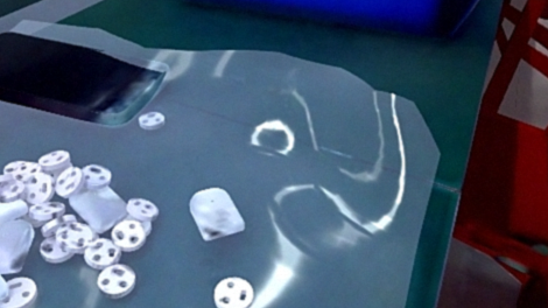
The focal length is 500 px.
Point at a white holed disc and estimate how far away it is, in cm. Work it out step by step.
Position in the image: (95, 252)
Opposite edges: (90, 265), (112, 243)
Span in pixels = √((112 − 90)² + (265 − 243)²) = 31 px
True span ≈ 1.6 cm
Distance from the camera = focal length × true span / span in pixels = 500 × 1.6 / 31 = 25.8 cm
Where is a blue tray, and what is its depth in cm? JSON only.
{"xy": [408, 0], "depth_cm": 47.6}
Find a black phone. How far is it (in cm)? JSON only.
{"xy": [105, 78], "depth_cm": 38.0}
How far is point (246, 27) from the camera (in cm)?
50.7
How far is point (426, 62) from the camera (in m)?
0.461
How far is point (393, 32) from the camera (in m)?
0.513
